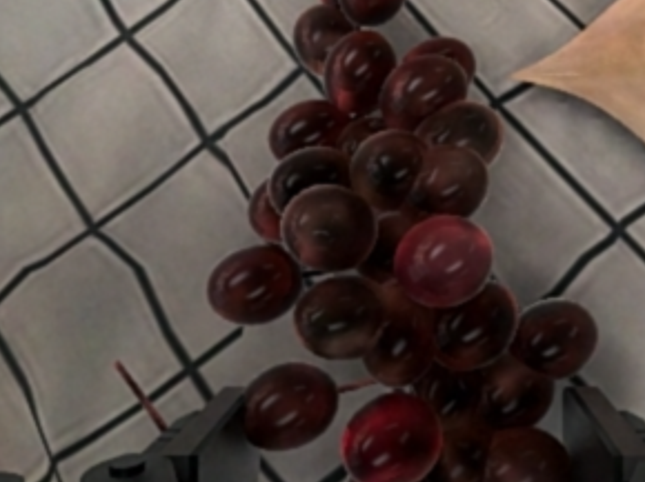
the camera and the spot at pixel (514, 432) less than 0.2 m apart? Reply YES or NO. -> YES
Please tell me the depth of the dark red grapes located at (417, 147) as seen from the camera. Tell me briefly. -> Roughly 0.122 m.
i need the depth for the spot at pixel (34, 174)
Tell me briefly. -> The depth is 0.202 m.
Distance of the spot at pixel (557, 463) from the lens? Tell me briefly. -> Somewhere near 0.126 m.
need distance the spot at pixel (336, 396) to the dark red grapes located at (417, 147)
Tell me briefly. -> Close to 0.054 m.
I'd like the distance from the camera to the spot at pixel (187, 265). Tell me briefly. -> Estimated at 0.189 m.
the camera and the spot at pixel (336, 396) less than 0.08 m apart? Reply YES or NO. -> NO
